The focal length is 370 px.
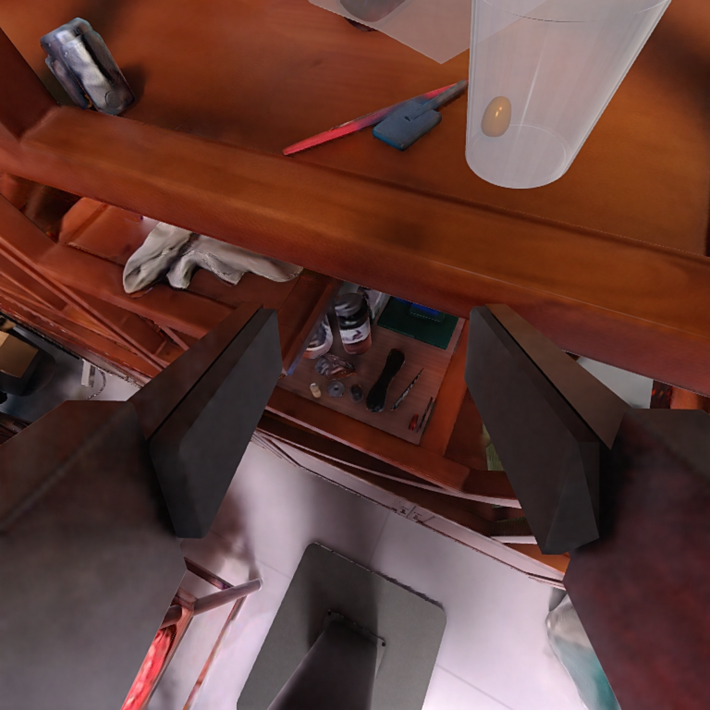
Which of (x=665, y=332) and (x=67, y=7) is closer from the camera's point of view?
(x=665, y=332)

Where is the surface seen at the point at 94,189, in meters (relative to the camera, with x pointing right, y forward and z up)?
(-0.125, 0.177, 0.079)

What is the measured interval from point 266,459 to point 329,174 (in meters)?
1.38

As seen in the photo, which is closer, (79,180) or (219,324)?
(219,324)

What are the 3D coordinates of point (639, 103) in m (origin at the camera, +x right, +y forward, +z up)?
(0.119, 0.156, 0.106)

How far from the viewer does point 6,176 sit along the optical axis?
16.89 inches

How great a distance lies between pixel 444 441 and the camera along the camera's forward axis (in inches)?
18.18

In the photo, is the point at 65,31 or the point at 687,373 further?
the point at 65,31

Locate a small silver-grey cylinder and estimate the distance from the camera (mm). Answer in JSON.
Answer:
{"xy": [90, 79], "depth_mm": 166}

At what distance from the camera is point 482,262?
0.12 m

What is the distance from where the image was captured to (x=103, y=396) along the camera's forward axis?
5.180 ft

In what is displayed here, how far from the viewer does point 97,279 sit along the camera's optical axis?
1.144 ft

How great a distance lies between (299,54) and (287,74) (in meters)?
0.02

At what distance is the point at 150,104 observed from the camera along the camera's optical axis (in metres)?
0.18

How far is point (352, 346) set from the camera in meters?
0.50

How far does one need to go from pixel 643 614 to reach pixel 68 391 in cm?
202.0

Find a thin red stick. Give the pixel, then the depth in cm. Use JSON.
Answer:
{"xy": [318, 138], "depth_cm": 15.7}

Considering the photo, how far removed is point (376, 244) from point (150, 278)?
27.7 cm

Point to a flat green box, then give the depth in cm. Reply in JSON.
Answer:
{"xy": [389, 318], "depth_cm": 54.2}

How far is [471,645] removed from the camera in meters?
1.11
